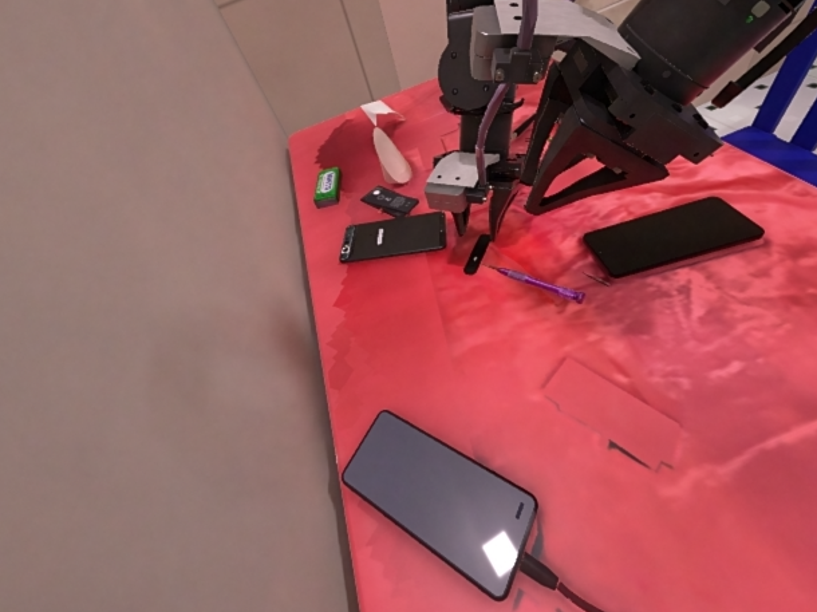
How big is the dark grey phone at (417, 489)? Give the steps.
Actual size ≈ 15.3 cm
Edge pixels: (355, 452), (523, 553)
Apparent size = √((523 - 355)² + (553 - 452)²) = 196 px
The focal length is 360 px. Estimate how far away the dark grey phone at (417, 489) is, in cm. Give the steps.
Depth = focal length × actual size / apparent size = 360 × 15.3 / 196 = 28.1 cm
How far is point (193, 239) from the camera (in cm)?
28.1
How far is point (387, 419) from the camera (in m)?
0.34
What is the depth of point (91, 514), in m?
0.13
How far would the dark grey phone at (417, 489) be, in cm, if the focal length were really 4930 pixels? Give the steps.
Depth = focal length × actual size / apparent size = 4930 × 15.3 / 196 = 384.8 cm
